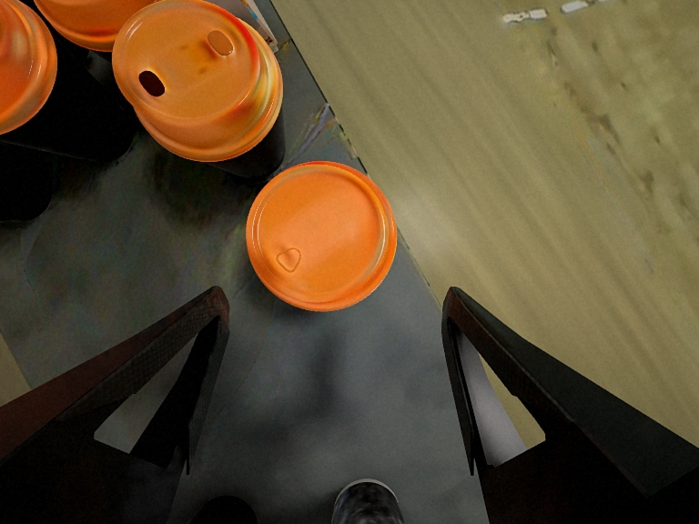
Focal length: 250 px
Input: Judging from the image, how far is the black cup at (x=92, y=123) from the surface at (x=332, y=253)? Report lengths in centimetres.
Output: 21.4
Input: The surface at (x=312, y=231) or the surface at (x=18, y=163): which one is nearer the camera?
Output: surface at (x=312, y=231)
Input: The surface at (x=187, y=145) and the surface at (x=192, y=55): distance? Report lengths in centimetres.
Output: 4.5
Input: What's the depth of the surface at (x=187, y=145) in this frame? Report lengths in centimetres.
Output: 14.5
